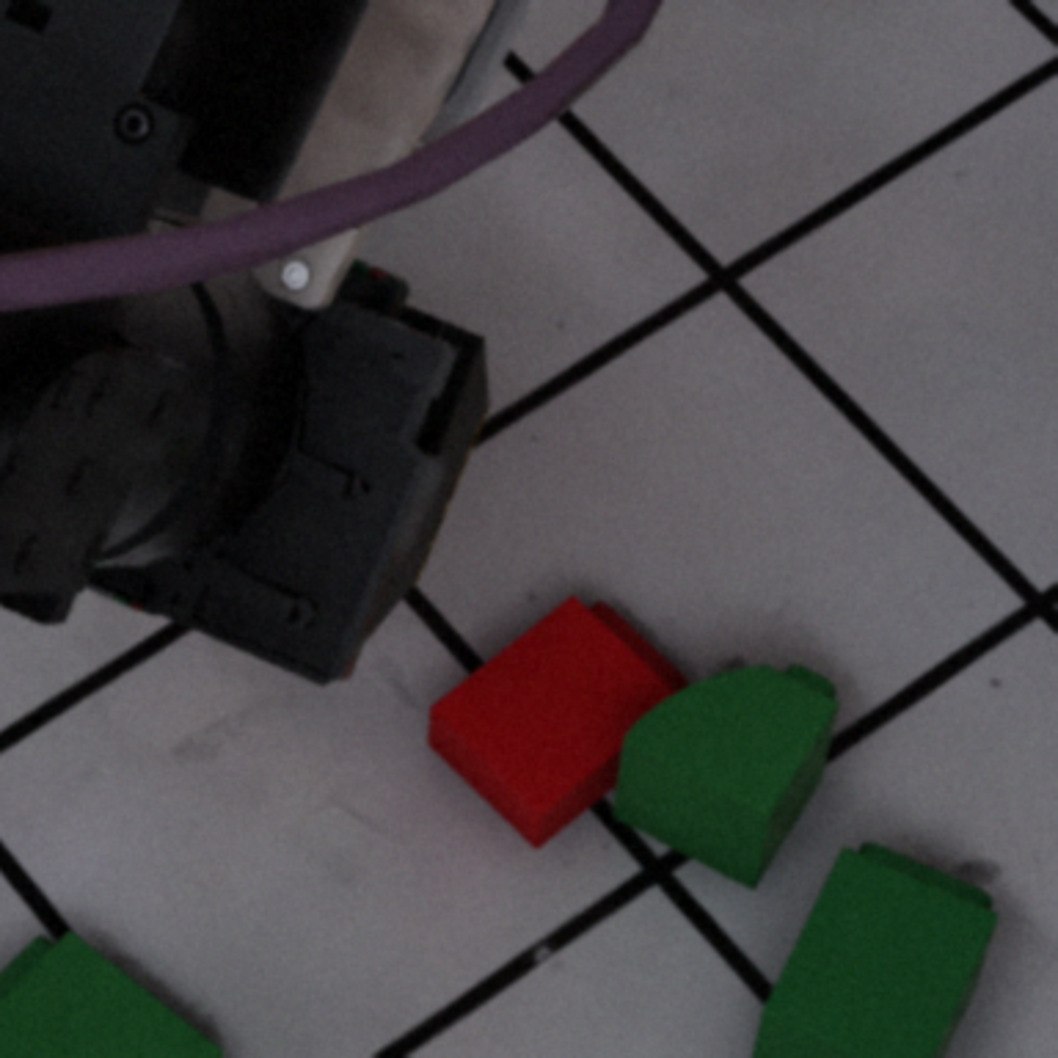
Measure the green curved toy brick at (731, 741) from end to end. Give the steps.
Physical size: about 4.2 cm
Opposite edges: (675, 850), (771, 666)
Size in the image = sqrt((771 - 675)^2 + (850 - 666)^2) = 208 px
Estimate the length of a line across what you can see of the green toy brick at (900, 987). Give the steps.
Physical size: about 3.6 cm
Opposite edges: (796, 939), (961, 1016)
Size in the image = sqrt((961 - 796)^2 + (1016 - 939)^2) = 182 px
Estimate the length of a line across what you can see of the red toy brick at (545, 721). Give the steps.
Physical size: about 4.5 cm
Opposite edges: (476, 793), (634, 631)
Size in the image = sqrt((634 - 476)^2 + (793 - 631)^2) = 226 px
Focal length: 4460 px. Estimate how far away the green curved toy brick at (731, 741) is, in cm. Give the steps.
Distance = focal length * physical size / size in the image = 4460 * 4.2 / 208 = 90.1 cm
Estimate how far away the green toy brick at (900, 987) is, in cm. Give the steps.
Distance = focal length * physical size / size in the image = 4460 * 3.6 / 182 = 88.2 cm
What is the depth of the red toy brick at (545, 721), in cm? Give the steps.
Distance = focal length * physical size / size in the image = 4460 * 4.5 / 226 = 88.8 cm
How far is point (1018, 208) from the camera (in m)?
0.951
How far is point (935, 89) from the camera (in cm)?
96.7
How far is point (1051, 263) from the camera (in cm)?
94.3
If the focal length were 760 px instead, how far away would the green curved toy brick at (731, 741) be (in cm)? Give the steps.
Distance = focal length * physical size / size in the image = 760 * 4.2 / 208 = 15.3 cm
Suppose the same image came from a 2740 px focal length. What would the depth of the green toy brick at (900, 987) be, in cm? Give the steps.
Distance = focal length * physical size / size in the image = 2740 * 3.6 / 182 = 54.2 cm
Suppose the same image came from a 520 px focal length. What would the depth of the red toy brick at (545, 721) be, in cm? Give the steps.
Distance = focal length * physical size / size in the image = 520 * 4.5 / 226 = 10.4 cm
